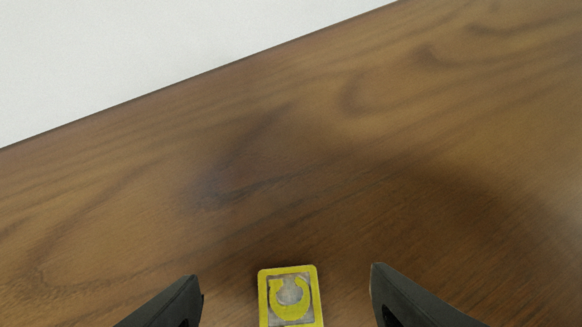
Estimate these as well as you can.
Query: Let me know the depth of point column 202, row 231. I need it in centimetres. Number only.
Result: 16.5
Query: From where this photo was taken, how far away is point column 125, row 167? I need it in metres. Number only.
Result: 0.183
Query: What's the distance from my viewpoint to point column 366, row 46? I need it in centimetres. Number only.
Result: 24.0
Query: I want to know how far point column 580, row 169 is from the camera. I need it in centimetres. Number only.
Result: 18.9
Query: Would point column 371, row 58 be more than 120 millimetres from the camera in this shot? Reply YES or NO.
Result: YES
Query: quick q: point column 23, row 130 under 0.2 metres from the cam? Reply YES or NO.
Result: NO
